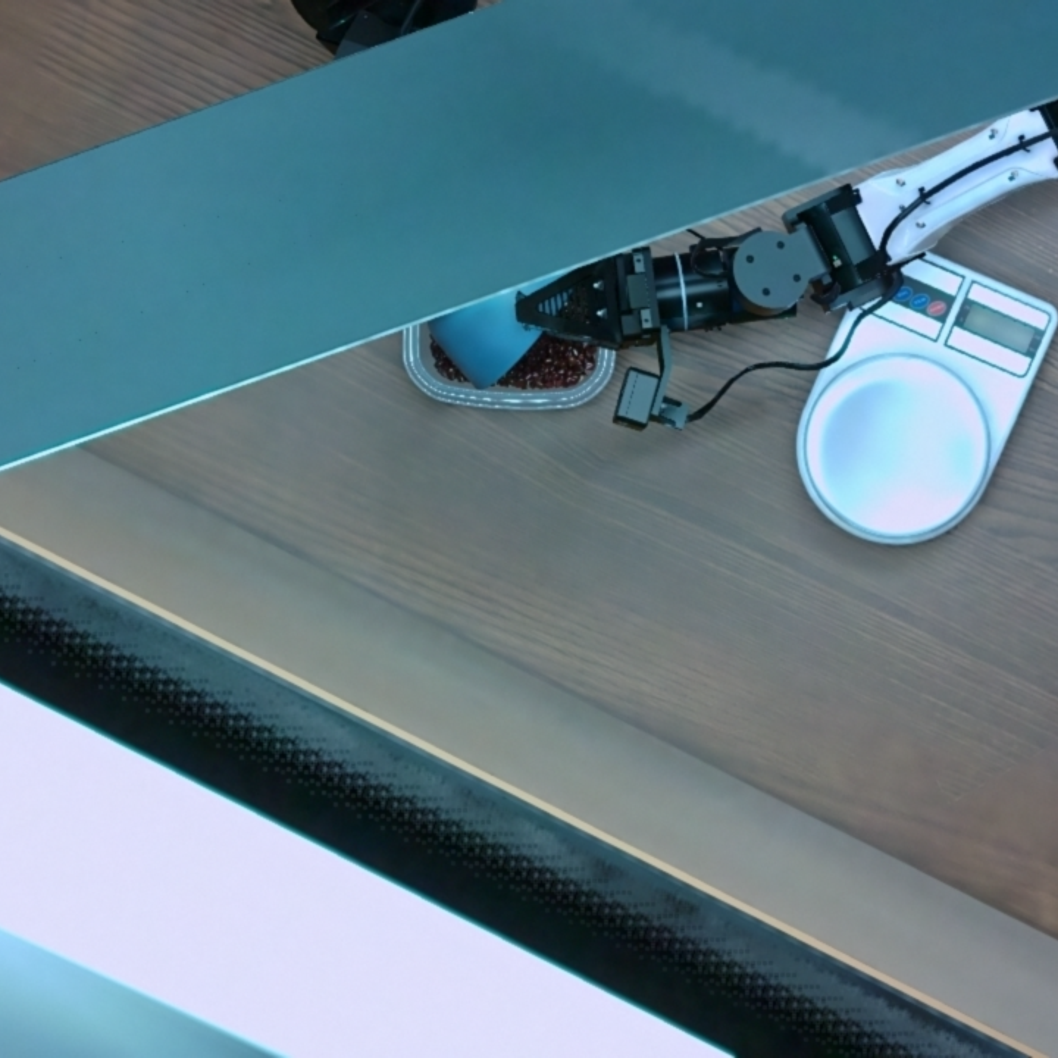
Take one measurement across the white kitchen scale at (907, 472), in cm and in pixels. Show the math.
Actual size ≈ 22.6 cm
Edge pixels: (855, 536), (973, 270)
Apparent size = √((973 − 855)² + (536 − 270)²) = 291 px
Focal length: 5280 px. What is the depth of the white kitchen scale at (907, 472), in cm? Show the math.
Distance = focal length × actual size / apparent size = 5280 × 22.6 / 291 = 410.1 cm
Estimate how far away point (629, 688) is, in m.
4.137
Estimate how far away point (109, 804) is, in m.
2.838
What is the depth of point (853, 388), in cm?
408.0
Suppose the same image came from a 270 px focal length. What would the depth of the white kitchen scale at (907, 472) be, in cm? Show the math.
Distance = focal length × actual size / apparent size = 270 × 22.6 / 291 = 21.0 cm
